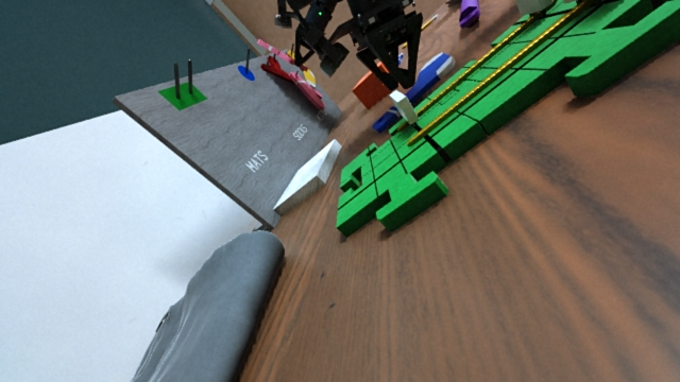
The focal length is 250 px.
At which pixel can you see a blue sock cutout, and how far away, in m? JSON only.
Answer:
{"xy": [430, 68], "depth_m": 0.396}

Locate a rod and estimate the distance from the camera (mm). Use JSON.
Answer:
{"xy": [570, 18], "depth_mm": 172}

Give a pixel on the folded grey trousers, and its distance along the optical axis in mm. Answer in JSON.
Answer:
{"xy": [236, 295], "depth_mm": 213}

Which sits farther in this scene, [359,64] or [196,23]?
[196,23]

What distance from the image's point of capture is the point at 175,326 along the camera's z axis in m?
0.296

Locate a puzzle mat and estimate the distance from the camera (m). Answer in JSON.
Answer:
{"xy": [391, 188], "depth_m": 0.189}

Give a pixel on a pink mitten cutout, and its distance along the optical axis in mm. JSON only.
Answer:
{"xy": [311, 96], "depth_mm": 761}

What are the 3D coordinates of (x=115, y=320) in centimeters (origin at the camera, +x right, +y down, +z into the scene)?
(-33.9, 19.6, 38.0)

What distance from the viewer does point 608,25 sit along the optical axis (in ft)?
0.464

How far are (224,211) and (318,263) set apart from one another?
49.1 centimetres

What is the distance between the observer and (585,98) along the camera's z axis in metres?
0.135

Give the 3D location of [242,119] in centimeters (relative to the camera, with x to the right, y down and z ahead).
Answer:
(-19.7, -14.6, 51.2)

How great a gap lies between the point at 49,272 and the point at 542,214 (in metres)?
0.568

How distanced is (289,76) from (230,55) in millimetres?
1076

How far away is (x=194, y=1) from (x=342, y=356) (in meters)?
2.186

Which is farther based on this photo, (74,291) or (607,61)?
(74,291)

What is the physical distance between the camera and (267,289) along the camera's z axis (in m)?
0.235

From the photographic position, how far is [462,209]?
5.58 inches

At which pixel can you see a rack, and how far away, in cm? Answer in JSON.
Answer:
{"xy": [273, 135], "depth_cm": 56.1}

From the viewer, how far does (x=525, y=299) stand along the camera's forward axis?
3.50 inches

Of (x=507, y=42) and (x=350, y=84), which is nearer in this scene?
(x=507, y=42)

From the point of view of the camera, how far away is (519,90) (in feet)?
0.520

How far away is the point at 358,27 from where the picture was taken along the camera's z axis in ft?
1.024
